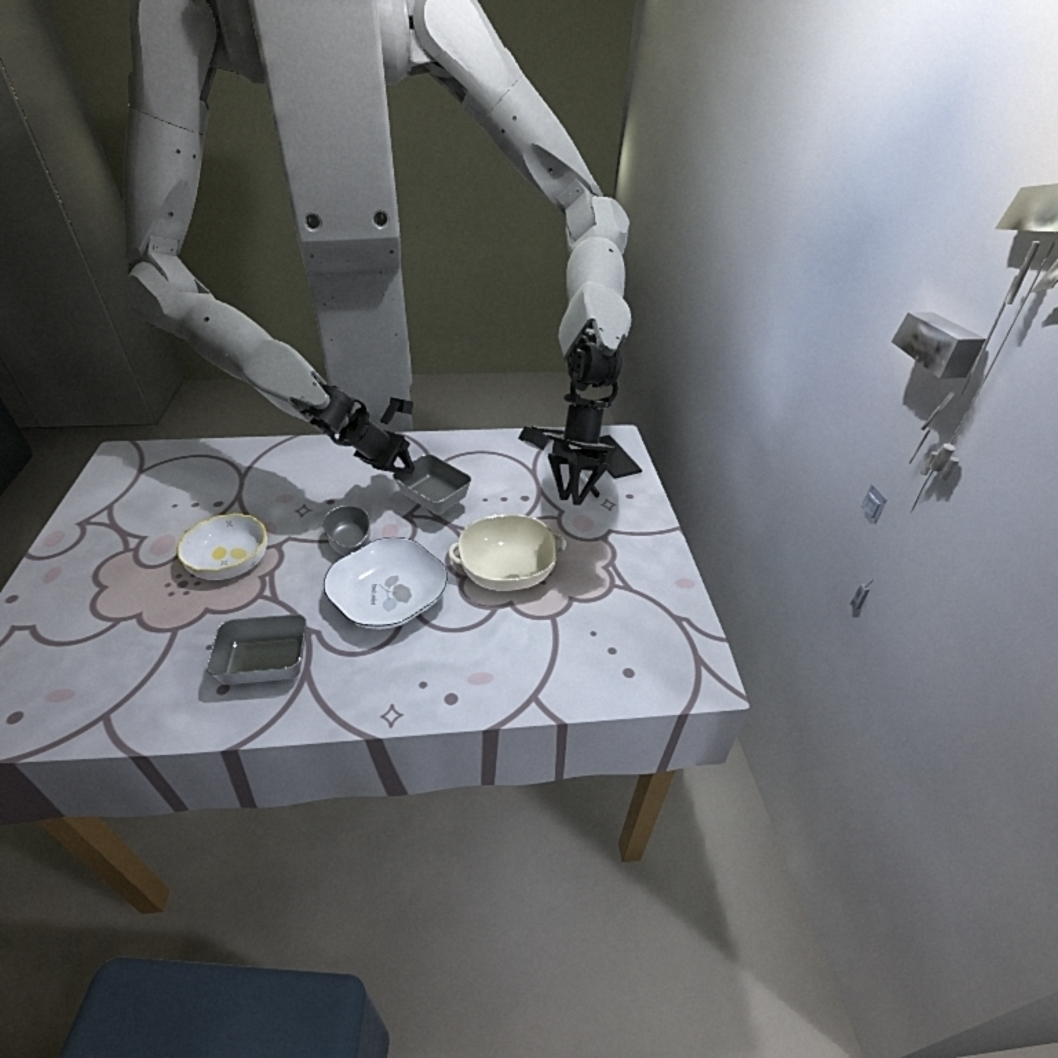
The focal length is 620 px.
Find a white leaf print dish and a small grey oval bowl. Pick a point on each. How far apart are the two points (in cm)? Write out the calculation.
White leaf print dish: at (371, 584), depth: about 107.0 cm
Small grey oval bowl: at (340, 526), depth: about 117.6 cm
Gap across the image: about 13.0 cm
Depth gap = 117.6 - 107.0 = 10.6 cm
Total distance = sqrt(gap across the image^2 + depth gap^2) = sqrt(13.0^2 + 10.6^2) = 16.8 cm
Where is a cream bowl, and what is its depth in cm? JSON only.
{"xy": [518, 540], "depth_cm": 116.1}
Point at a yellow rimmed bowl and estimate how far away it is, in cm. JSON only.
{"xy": [236, 535], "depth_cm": 114.9}
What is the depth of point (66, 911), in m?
1.330
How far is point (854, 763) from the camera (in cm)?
117.4
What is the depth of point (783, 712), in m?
1.435
